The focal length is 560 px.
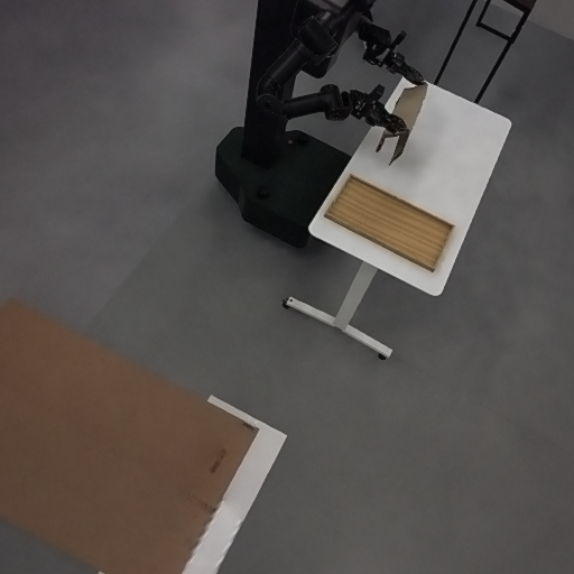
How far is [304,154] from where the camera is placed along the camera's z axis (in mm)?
3130

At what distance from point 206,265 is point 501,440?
176.5 cm

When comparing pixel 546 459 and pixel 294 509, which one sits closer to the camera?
pixel 294 509

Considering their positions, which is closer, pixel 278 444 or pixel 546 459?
pixel 278 444

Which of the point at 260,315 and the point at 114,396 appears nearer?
the point at 114,396

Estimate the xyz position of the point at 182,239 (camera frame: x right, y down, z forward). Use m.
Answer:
(-0.579, -0.263, 3.095)

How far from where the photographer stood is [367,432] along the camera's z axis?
8.889 feet

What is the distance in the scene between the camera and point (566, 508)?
105.42 inches

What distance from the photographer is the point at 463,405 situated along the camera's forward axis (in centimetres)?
286.3

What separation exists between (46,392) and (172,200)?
49.74 inches

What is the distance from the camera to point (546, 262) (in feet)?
11.26

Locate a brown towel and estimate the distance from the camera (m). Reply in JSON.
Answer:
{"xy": [408, 95], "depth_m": 2.464}

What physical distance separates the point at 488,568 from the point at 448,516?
26.2 centimetres

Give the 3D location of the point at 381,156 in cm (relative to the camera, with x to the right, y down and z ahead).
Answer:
(43.1, -59.4, 254.8)

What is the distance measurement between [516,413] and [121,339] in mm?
2038

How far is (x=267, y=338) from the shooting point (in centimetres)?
287.6

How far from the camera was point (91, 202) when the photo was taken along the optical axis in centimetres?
312.2

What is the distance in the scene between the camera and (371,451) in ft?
8.75

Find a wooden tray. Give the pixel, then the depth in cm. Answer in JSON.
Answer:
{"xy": [359, 197], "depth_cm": 239.3}
